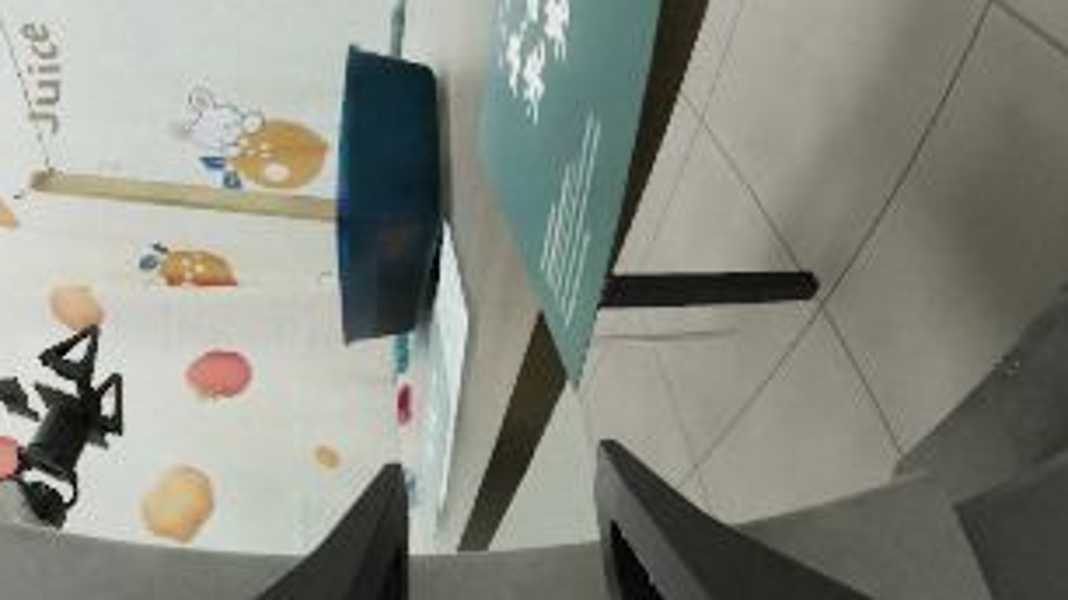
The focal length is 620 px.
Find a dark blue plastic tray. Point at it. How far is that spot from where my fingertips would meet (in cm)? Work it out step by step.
Where the fingertips would meet: at (500, 477), depth: about 10.7 cm
Dark blue plastic tray: at (392, 144), depth: about 37.1 cm
Forward = object depth - fingertip depth = 37.1 - 10.7 = 26.4 cm
Right of the fingertips: about -4.8 cm
Down from the fingertips: about -8.9 cm
Straight-line distance = sqrt(forward^2 + right^2 + down^2) = sqrt(26.4^2 + (-4.8)^2 + (-8.9)^2) = 28.3 cm
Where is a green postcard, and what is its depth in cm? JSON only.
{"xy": [581, 81], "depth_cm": 13.3}
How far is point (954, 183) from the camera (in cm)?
68.3
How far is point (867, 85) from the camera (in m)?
0.861
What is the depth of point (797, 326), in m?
1.040
